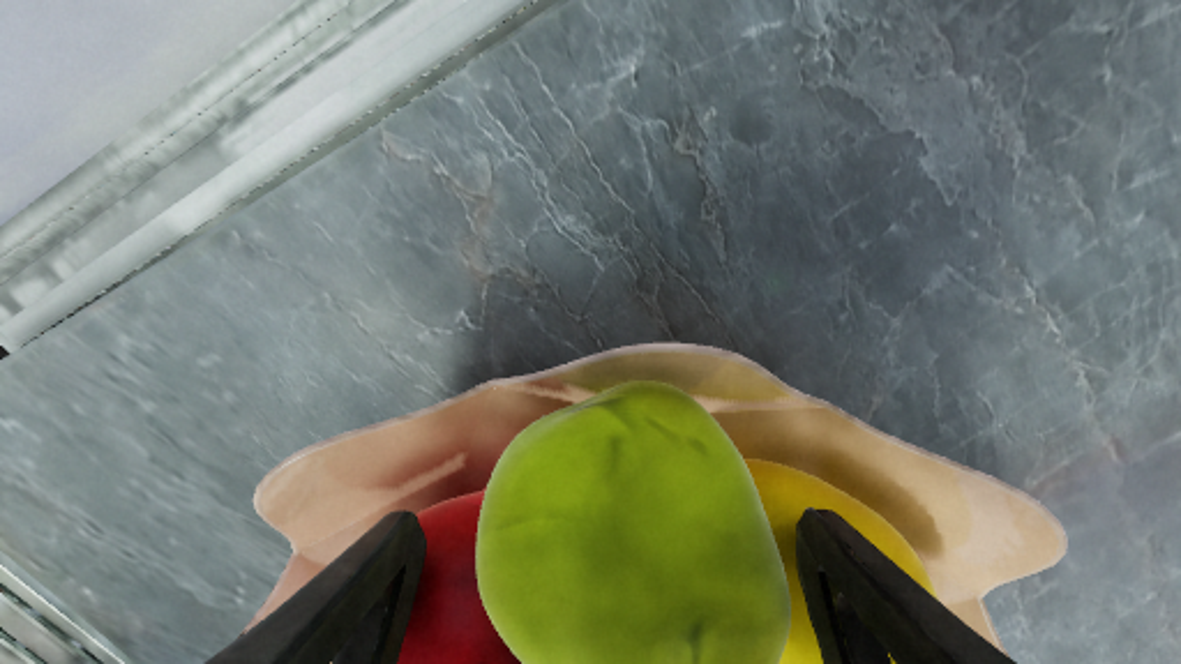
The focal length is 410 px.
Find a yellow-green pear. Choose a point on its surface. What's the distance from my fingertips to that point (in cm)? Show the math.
Where the fingertips would meet: pixel (605, 536), depth ≈ 9.4 cm
Yellow-green pear: pixel (642, 499), depth ≈ 6.8 cm
Forward = object depth − fingertip depth = 6.8 − 9.4 = -2.6 cm
Right of the fingertips ≈ 0.5 cm
Down from the fingertips ≈ -1.9 cm
Distance = √(forward² + right² + down²) = √((-2.6)² + 0.5² + (-1.9)²) = 3.3 cm
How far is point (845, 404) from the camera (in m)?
0.162
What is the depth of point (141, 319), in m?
0.159
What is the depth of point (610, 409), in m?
0.081
